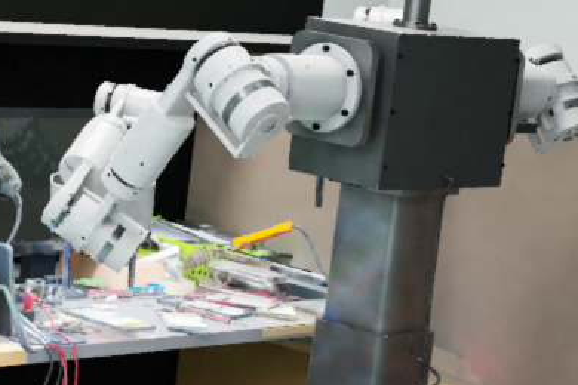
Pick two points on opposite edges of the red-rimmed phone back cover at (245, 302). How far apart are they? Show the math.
Actual size ≈ 16.8 cm
Opposite edges: (187, 293), (278, 307)
Size in pixels = sqrt((278 - 187)^2 + (307 - 293)^2) = 92 px
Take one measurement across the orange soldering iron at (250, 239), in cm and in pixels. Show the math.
Actual size ≈ 15.7 cm
Opposite edges: (211, 252), (291, 226)
Size in pixels = sqrt((291 - 211)^2 + (252 - 226)^2) = 84 px
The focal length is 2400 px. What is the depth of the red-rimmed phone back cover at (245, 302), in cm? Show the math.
Distance = focal length * actual size / size in pixels = 2400 * 16.8 / 92 = 438.3 cm
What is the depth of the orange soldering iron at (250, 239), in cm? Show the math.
Distance = focal length * actual size / size in pixels = 2400 * 15.7 / 84 = 448.6 cm
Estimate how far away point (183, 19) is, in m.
4.577
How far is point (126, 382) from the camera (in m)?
4.631
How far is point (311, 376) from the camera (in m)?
3.671
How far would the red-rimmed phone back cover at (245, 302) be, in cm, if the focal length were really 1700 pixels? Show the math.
Distance = focal length * actual size / size in pixels = 1700 * 16.8 / 92 = 310.4 cm
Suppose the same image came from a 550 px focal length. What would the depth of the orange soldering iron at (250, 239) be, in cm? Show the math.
Distance = focal length * actual size / size in pixels = 550 * 15.7 / 84 = 102.8 cm
